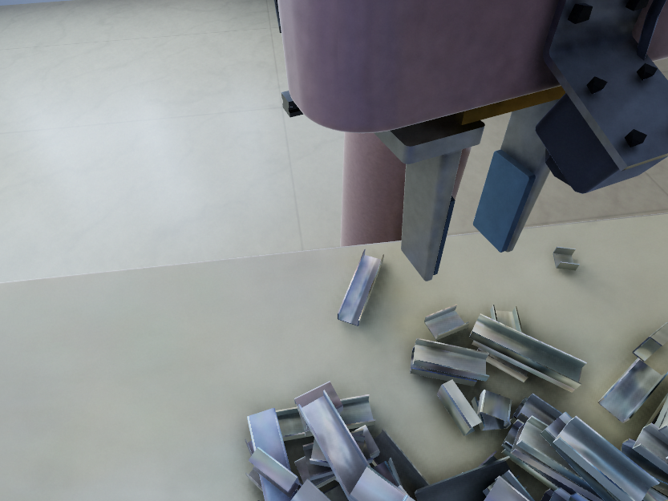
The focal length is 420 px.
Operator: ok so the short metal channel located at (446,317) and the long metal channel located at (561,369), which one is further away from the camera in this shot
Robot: The short metal channel.
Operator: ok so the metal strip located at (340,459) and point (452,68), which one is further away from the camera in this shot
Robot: The metal strip located at (340,459).
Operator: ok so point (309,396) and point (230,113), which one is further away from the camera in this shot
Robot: Point (230,113).
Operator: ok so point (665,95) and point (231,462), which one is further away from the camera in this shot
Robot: Point (231,462).
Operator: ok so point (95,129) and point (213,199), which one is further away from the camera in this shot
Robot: Point (95,129).
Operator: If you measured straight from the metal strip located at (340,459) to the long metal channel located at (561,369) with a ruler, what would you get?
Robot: 0.116 meters.
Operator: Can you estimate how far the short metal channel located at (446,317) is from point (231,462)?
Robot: 0.133 meters.
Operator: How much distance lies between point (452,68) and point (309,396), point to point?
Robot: 0.140 meters.
